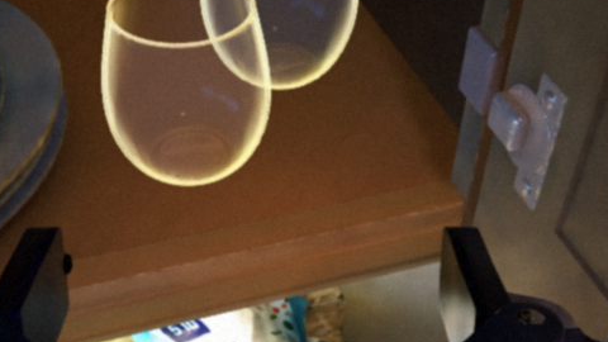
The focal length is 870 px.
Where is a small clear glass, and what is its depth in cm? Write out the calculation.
Pixel: (183, 66)
Edge pixels: (101, 83), (269, 83)
Span in the image = 269 - 101 = 168 px
Real span ~ 7.9 cm
Depth = focal length * real span / span in the image = 870 * 7.9 / 168 = 40.9 cm
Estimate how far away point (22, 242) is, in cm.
18.5
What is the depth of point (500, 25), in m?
0.37
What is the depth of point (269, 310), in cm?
88.1
